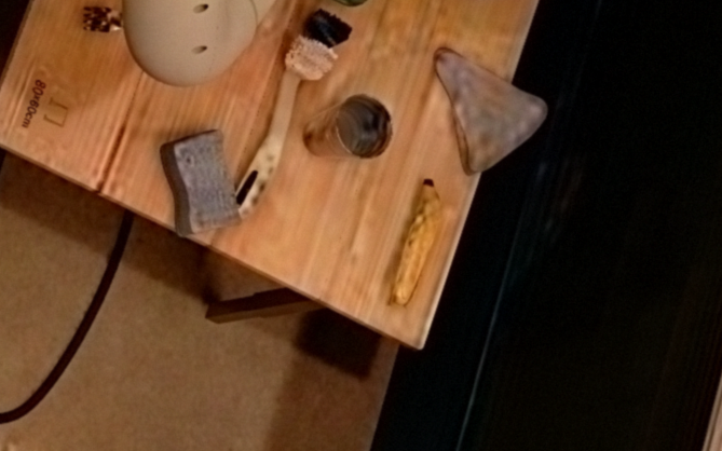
Euclidean the grey purple cloth seen at column 485, row 111–the blue grey sponge seen at column 202, row 208 (m)	0.42
viewer distance to the tall tapered cup seen at column 372, row 130 (m)	4.44
Euclidean the tall tapered cup seen at column 372, row 130–the spot at pixel column 399, row 140 (m)	0.10
